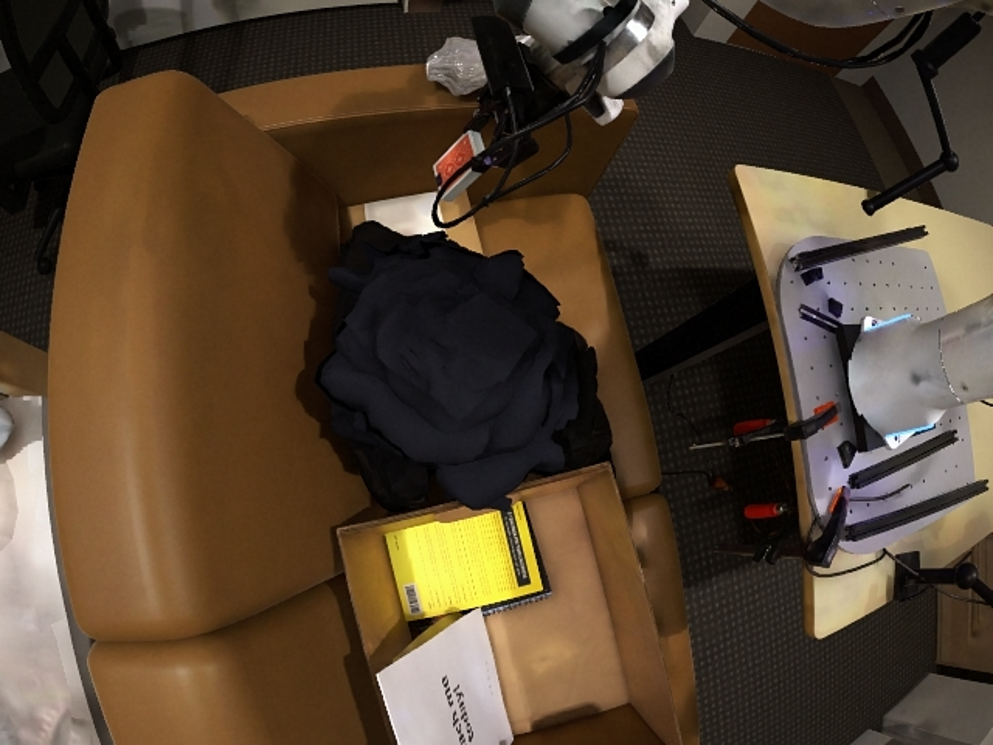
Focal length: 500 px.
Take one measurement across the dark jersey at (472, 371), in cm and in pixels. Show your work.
Actual size ≈ 27.1 cm
Endpoints: (330, 353), (578, 385)
Size in the image = √((578 − 330)² + (385 − 353)²) = 250 px
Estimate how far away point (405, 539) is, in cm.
70.3
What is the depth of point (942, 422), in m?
0.593
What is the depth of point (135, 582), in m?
0.297
